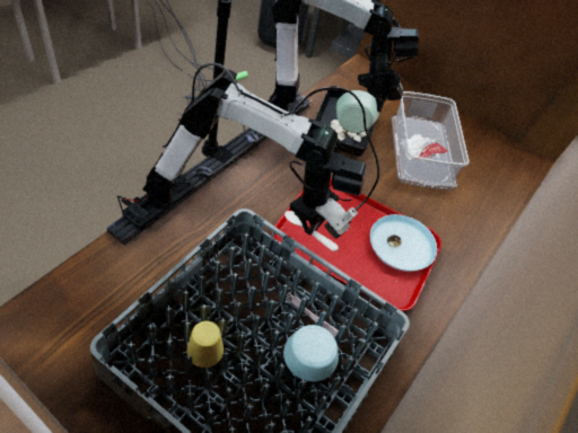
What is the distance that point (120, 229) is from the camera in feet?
4.176

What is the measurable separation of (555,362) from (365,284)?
913 mm

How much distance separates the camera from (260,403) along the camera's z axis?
107.0 centimetres

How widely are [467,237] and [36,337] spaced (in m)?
1.130

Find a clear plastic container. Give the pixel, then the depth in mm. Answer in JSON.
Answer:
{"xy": [405, 180], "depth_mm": 1556}

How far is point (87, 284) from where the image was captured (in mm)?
1184

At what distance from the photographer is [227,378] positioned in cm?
107.4

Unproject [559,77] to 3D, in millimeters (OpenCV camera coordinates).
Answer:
(837, -431, 1570)

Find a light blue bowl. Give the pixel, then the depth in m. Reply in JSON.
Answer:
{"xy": [307, 356], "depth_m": 1.046}

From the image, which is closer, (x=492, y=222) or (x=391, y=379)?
(x=391, y=379)

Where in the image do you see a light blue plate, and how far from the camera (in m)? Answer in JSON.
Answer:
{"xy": [419, 240], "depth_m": 1.404}

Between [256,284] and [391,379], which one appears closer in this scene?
[391,379]

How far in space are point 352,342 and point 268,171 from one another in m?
0.577

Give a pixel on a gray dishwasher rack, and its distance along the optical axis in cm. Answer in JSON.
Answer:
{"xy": [392, 320], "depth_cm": 116.8}

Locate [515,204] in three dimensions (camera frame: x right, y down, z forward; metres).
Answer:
(0.697, -0.036, 1.562)

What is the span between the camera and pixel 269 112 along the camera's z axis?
3.252 feet

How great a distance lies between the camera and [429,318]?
126.1 cm

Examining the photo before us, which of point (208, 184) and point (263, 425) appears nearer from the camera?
point (263, 425)

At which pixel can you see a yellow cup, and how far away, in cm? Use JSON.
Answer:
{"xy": [208, 341], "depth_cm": 101.2}

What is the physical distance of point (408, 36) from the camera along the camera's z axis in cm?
132.9

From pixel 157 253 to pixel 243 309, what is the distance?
0.263 meters

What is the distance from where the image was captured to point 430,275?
134.4 centimetres

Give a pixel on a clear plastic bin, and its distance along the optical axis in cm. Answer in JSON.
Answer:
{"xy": [434, 108], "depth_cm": 170.8}
